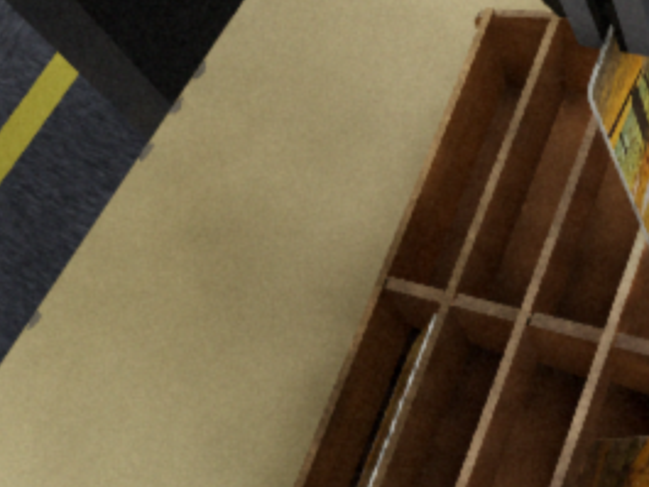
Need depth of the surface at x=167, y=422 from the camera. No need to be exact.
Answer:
about 42 cm
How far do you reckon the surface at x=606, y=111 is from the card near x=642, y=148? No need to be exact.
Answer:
about 3 cm
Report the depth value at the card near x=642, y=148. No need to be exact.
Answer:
about 23 cm
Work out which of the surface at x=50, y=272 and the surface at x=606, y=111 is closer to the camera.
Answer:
the surface at x=606, y=111
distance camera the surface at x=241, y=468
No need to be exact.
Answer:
about 41 cm
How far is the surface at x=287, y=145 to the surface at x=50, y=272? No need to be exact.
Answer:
about 92 cm
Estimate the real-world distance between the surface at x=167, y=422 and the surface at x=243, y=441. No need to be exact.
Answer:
about 3 cm
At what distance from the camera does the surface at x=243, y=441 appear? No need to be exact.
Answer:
about 41 cm
